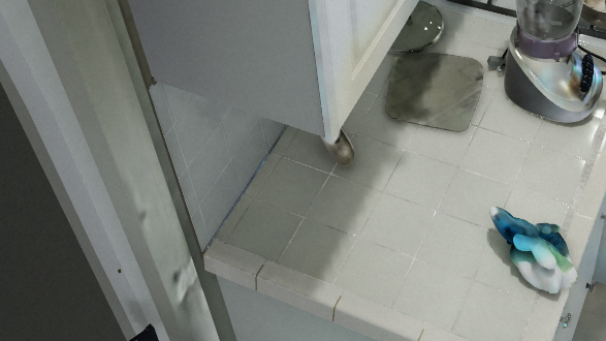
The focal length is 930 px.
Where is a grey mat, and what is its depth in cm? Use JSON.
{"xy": [411, 98], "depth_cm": 191.5}
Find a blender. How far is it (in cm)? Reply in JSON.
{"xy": [555, 84], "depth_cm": 179.6}
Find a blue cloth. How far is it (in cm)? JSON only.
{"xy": [540, 246], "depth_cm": 156.9}
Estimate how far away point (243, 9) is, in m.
1.169
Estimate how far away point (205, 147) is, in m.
1.600
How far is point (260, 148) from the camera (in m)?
1.813
